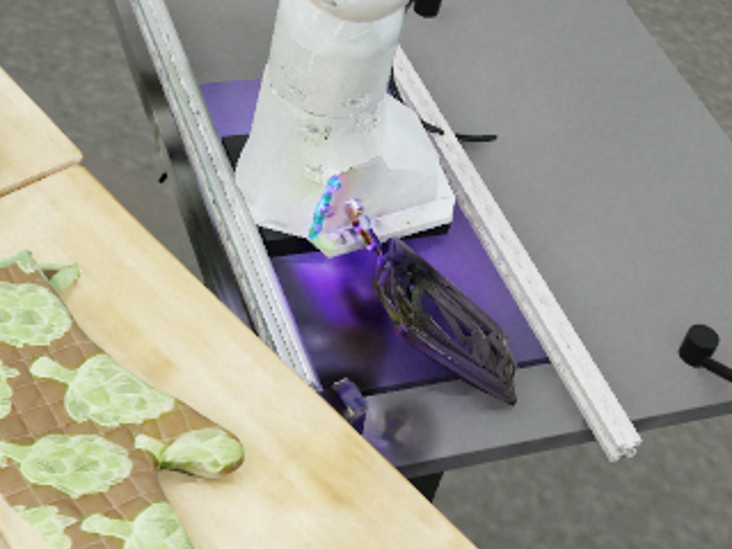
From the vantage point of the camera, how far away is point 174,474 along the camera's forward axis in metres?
1.058

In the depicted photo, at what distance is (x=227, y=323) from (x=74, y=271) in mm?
129

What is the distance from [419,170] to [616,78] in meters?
0.457

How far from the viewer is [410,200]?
141.7 cm

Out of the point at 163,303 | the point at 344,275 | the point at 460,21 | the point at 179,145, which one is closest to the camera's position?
the point at 163,303

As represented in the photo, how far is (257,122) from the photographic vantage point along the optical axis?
1.351 m

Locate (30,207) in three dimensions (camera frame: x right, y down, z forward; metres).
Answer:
(-0.279, -0.056, 1.210)

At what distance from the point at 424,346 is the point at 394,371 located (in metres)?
0.054

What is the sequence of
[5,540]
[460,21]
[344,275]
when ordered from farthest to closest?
[460,21] → [344,275] → [5,540]

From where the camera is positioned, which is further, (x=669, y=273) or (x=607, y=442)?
(x=669, y=273)

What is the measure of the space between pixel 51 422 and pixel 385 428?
36.0 centimetres

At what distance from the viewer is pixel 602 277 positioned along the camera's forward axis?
58.97 inches

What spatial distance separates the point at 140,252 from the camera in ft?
3.935

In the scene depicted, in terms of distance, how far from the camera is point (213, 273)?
1.394 metres

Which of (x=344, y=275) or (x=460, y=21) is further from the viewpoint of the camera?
(x=460, y=21)

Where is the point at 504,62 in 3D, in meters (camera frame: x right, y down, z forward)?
(0.165, -0.252, 1.722)

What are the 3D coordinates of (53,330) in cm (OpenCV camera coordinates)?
(-23.4, 4.2, 109.3)

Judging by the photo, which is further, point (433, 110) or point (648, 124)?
point (648, 124)

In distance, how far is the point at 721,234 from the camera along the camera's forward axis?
1.583 m

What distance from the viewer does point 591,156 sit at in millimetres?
1632

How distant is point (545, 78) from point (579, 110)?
63 millimetres

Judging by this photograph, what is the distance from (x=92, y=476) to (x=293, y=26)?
44.5cm

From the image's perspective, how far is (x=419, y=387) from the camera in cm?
134.6
